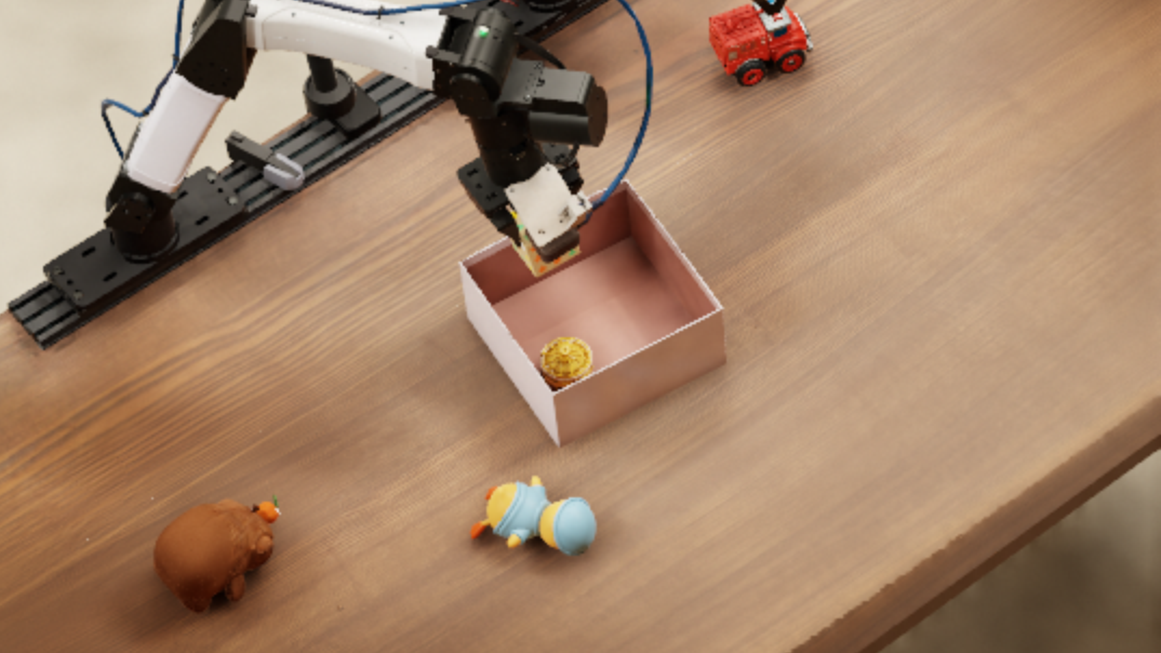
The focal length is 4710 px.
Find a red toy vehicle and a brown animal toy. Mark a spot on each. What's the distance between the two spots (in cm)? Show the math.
Red toy vehicle: at (751, 31), depth ≈ 472.0 cm
Brown animal toy: at (189, 556), depth ≈ 441.2 cm
Offset across the image ≈ 75.4 cm
Depth offset = 472.0 - 441.2 = 30.8 cm
Distance = √(offset across the image² + depth offset²) = √(75.4² + 30.8²) = 81.4 cm
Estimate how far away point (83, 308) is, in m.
4.650
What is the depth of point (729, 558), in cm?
444.7
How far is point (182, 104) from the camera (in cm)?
443.9
